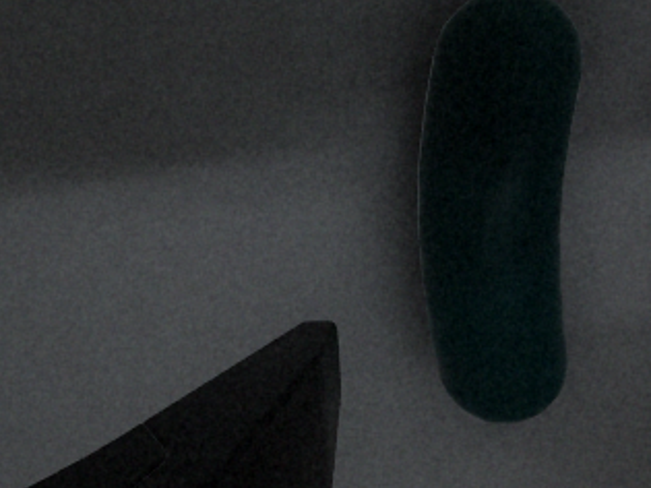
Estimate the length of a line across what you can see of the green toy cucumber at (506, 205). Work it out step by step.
Physical size: about 2.3 cm
Edge pixels: (417, 201), (562, 208)
Size in the image = sqrt((562 - 417)^2 + (208 - 201)^2) = 145 px
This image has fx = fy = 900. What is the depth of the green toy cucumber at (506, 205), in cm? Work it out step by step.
Distance = focal length * physical size / size in the image = 900 * 2.3 / 145 = 14.3 cm
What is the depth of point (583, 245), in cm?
16.8
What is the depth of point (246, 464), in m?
0.072
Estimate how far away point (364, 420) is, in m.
0.180
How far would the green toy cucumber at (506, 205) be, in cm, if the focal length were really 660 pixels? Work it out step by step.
Distance = focal length * physical size / size in the image = 660 * 2.3 / 145 = 10.5 cm
